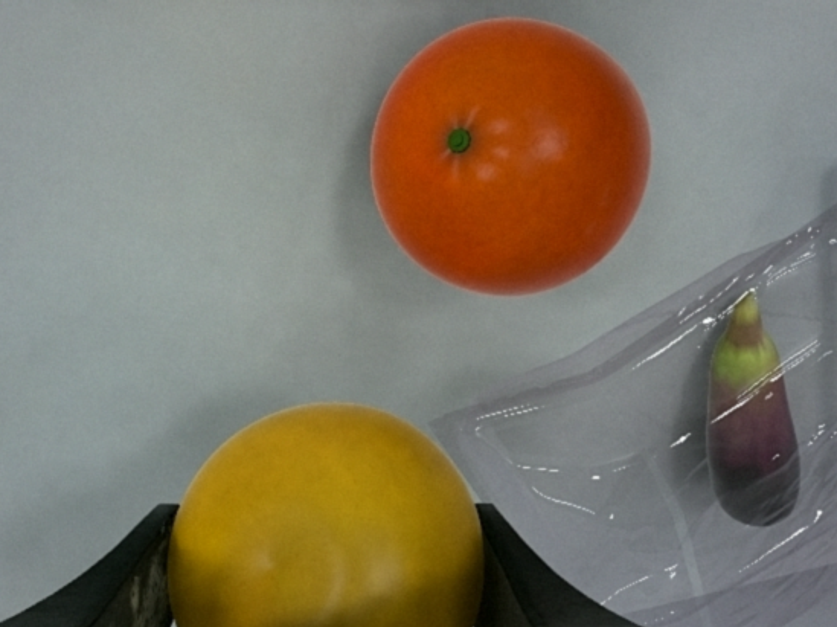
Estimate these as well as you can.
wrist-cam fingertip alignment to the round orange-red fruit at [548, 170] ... right 5 centimetres, up 9 centimetres
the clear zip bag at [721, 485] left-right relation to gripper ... right
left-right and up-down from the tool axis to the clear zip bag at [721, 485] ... right 15 centimetres, down 4 centimetres
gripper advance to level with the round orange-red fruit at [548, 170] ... 2 centimetres
